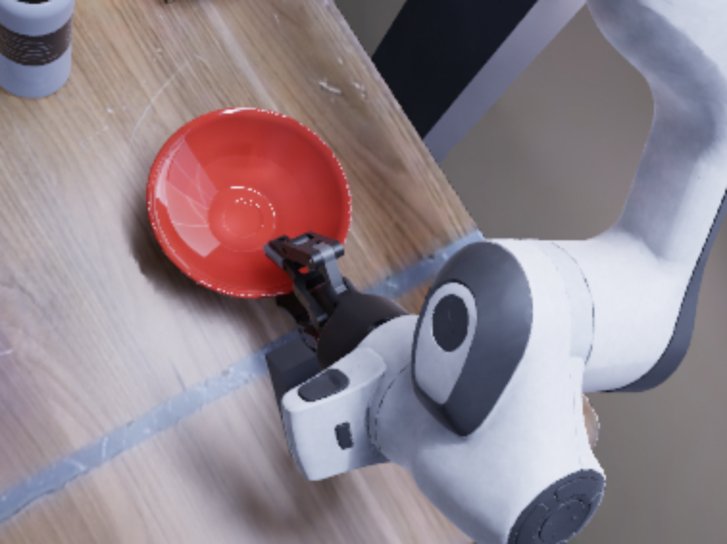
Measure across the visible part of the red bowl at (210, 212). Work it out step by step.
Actual size ≈ 16.4 cm
Opposite edges: (175, 266), (317, 135)
Apparent size = sqrt((317 - 175)^2 + (266 - 135)^2) = 193 px
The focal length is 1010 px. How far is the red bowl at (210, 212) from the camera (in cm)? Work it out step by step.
Distance = focal length * actual size / apparent size = 1010 * 16.4 / 193 = 85.8 cm
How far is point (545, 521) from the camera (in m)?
0.561
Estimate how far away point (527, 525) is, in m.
0.554
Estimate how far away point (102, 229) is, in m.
0.818
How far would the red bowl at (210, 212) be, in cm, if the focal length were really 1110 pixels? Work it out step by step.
Distance = focal length * actual size / apparent size = 1110 * 16.4 / 193 = 94.3 cm
